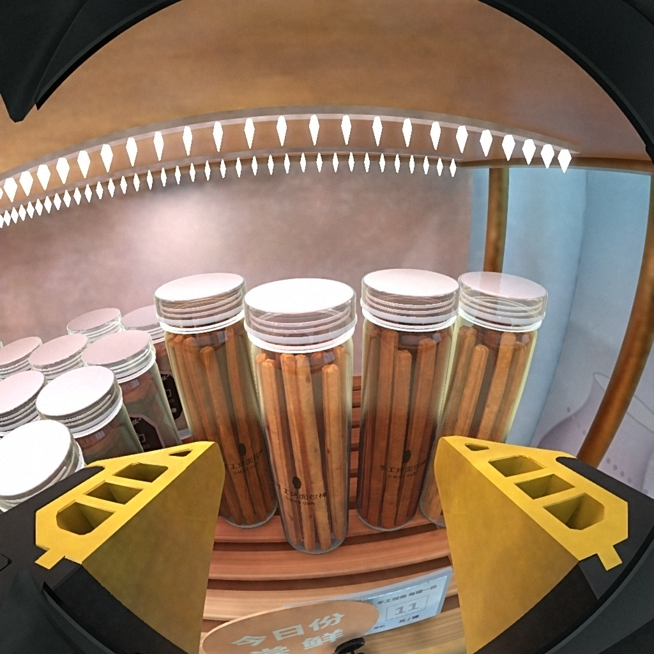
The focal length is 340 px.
Where along the depth axis is the clear breadstick container at <305, 410>, counting from the camera? Answer: Maybe 6.2 inches.
For the spot at pixel <455, 1> and the spot at pixel <376, 155>, whose distance to the camera is larger? Answer: The spot at pixel <376, 155> is the farther one.
What depth would a depth sensor at the camera report for the spot at pixel <94, 225>? Answer: I'd say 14.5 inches.
